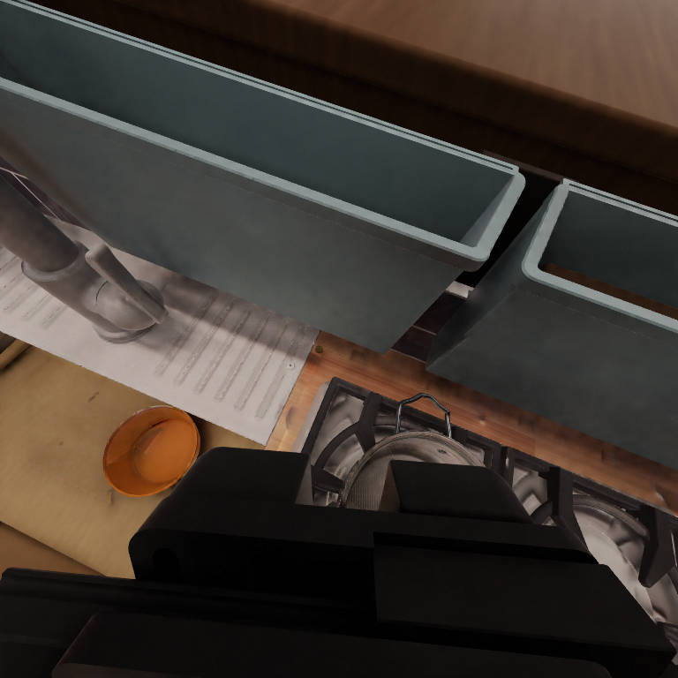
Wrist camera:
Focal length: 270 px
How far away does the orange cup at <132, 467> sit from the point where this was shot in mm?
Approx. 264 millimeters
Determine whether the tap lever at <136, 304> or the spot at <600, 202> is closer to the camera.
The spot at <600, 202>
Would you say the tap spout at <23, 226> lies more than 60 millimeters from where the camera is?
Yes
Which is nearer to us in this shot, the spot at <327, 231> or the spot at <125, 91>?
The spot at <327, 231>
